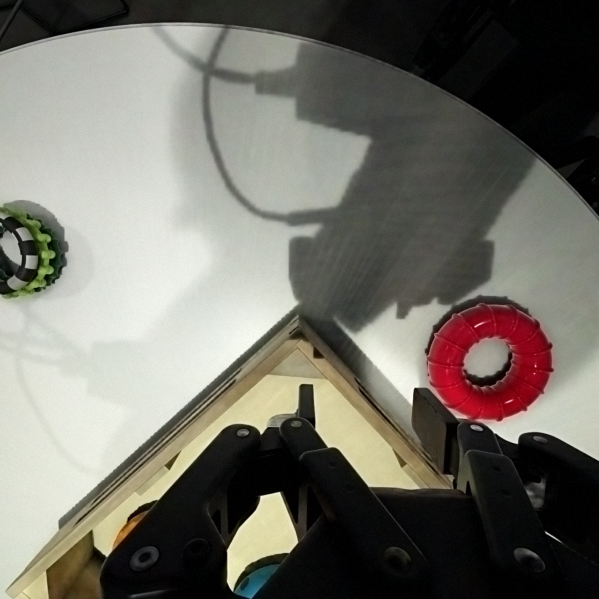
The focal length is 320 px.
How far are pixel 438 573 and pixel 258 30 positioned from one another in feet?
1.014

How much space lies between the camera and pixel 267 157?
24.5 cm

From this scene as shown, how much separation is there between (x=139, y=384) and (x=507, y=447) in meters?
0.265

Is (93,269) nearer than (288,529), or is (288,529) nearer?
(93,269)

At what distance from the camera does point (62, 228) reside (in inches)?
9.98

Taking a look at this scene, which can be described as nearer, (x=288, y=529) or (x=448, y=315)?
(x=448, y=315)

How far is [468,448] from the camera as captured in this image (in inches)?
4.02

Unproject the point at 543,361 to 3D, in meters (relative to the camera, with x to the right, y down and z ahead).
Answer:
(0.184, 0.047, 0.239)

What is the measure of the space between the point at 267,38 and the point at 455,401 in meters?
0.308

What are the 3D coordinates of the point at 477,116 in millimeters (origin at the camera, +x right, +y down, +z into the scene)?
(134, -138, 240)

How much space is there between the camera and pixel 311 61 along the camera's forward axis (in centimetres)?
23.5

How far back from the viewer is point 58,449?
0.281 meters

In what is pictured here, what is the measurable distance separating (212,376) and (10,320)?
174 mm

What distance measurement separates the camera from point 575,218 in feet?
0.821

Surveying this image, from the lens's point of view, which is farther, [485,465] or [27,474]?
[27,474]

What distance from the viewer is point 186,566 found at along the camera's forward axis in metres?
0.062

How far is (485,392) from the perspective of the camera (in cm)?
25.1
